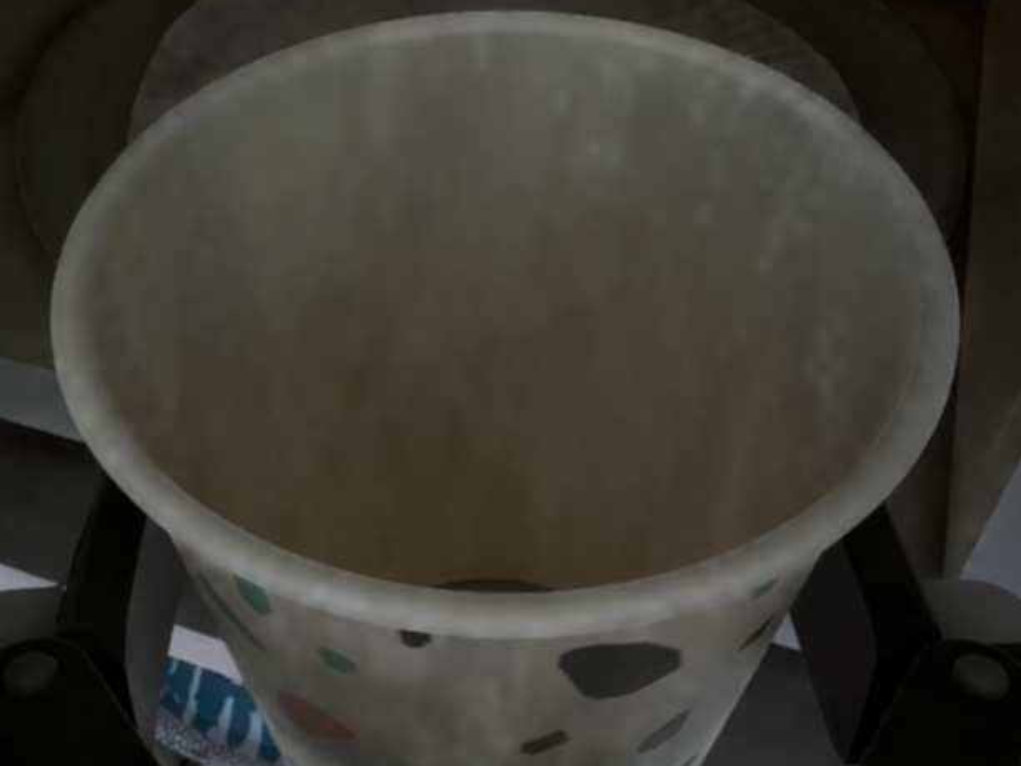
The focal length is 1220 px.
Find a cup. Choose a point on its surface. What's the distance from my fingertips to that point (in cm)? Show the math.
Where the fingertips would meet: at (488, 435), depth ~ 17.0 cm
Cup: at (508, 553), depth ~ 21.3 cm
Ahead = object depth - fingertip depth = 21.3 - 17.0 = 4.3 cm
Right of the fingertips ~ 0.5 cm
Down from the fingertips ~ 2.4 cm
Distance = sqrt(ahead**2 + right**2 + down**2) = sqrt(4.3**2 + 0.5**2 + 2.4**2) = 4.9 cm
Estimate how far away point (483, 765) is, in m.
0.122
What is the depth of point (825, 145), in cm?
13.7
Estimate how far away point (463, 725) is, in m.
0.114
